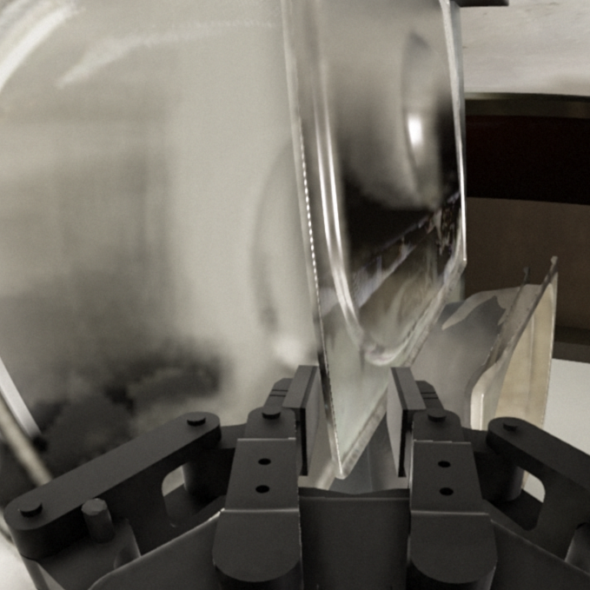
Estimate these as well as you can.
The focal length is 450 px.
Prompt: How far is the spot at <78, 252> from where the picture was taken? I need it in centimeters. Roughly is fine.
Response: 9

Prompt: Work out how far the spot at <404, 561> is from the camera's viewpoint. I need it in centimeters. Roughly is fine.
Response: 6

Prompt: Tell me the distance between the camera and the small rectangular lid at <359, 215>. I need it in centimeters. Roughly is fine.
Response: 16

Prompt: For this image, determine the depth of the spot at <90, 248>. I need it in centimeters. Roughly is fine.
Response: 9

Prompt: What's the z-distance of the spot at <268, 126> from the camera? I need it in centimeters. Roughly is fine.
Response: 15

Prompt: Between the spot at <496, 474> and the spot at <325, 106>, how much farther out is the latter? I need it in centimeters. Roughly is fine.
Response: 4

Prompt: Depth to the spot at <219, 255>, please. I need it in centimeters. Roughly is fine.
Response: 13

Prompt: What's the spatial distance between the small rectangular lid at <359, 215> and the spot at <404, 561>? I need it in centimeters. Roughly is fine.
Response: 12

